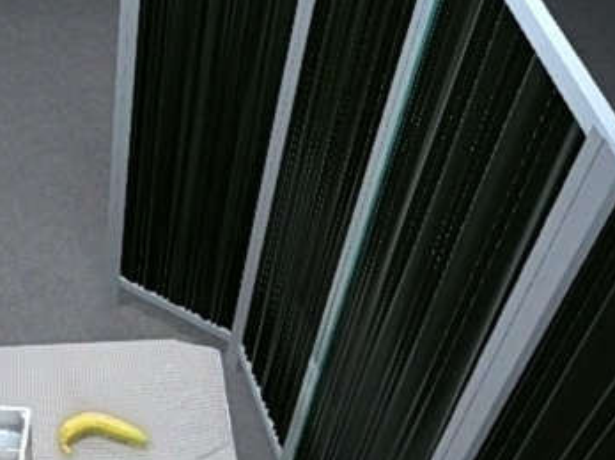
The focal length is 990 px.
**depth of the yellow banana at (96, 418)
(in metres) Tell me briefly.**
2.00 m or so.

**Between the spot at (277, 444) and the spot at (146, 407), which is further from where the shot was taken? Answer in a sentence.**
The spot at (277, 444) is the more distant one.

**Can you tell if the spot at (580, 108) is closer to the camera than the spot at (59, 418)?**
yes

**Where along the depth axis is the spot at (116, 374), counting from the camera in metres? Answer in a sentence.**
It's about 2.13 m away.

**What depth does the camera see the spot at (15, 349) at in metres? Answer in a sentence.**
The depth is 2.13 m.

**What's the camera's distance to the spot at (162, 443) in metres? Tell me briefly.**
2.03 m from the camera.

